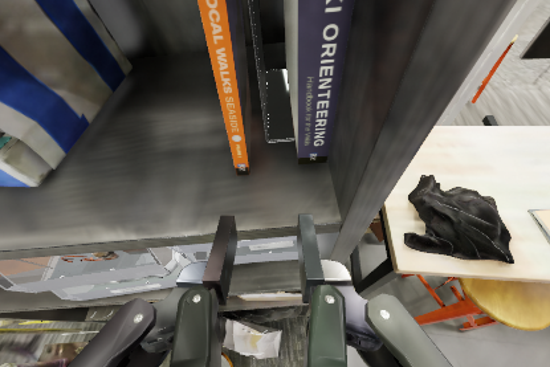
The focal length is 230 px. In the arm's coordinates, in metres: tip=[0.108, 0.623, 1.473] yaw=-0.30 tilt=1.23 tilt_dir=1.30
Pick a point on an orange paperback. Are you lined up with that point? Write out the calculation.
Orange paperback: at (221, 3)
Going straight down, the gripper lands at: (294, 323)
Offset right in the image ≈ -0.019 m
Offset up in the image ≈ 0.096 m
Image right, in the arm's axes = (cos(yaw), sin(yaw)) = (cos(-0.30), sin(-0.30)) = (0.955, -0.296)
Image up, in the arm's axes = (-sin(yaw), cos(yaw)) = (0.296, 0.955)
Move = offset right × image right + offset up × image up = -0.019 × (0.955, -0.296) + 0.096 × (0.296, 0.955) = (0.010, 0.097) m
Target = tip + move = (0.108, 0.623) + (0.010, 0.097) = (0.118, 0.720) m
Distance to move = √(0.010² + 0.097²) = 0.098 m
Lined up (within 0.02 m)? 0.098 ≥ 0.02, so no
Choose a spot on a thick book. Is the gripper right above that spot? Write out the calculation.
Thick book: at (313, 85)
Going straight down, the gripper lands at: (294, 323)
Offset right in the image ≈ 0.033 m
Offset up in the image ≈ 0.106 m
Image right, in the arm's axes = (cos(yaw), sin(yaw)) = (cos(-0.30), sin(-0.30)) = (0.955, -0.296)
Image up, in the arm's axes = (-sin(yaw), cos(yaw)) = (0.296, 0.955)
Move = offset right × image right + offset up × image up = 0.033 × (0.955, -0.296) + 0.106 × (0.296, 0.955) = (0.063, 0.091) m
Target = tip + move = (0.108, 0.623) + (0.063, 0.091) = (0.171, 0.714) m
Distance to move = √(0.063² + 0.091²) = 0.111 m
Lined up (within 0.02 m)? 0.111 ≥ 0.02, so no
